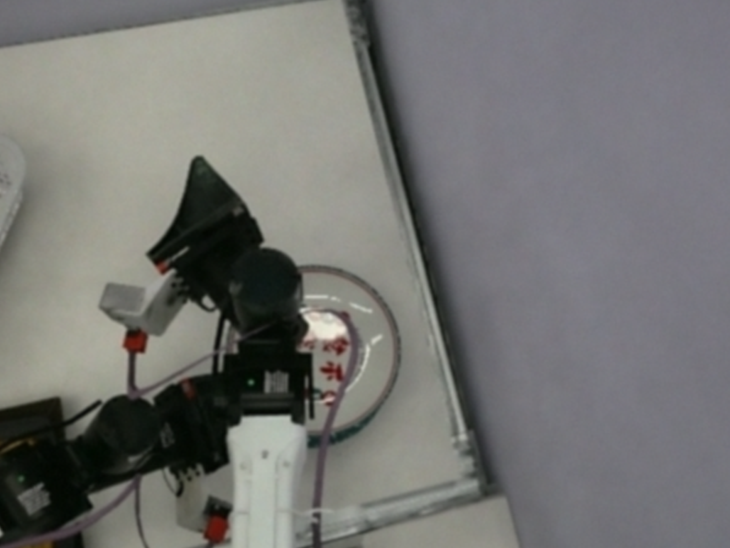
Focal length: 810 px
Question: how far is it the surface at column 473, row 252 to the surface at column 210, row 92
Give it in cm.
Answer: 45.9

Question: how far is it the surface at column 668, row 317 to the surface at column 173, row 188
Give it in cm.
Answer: 77.5

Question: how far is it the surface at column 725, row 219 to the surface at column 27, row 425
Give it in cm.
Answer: 85.8

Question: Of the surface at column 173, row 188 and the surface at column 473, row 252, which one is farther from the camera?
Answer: surface at column 173, row 188

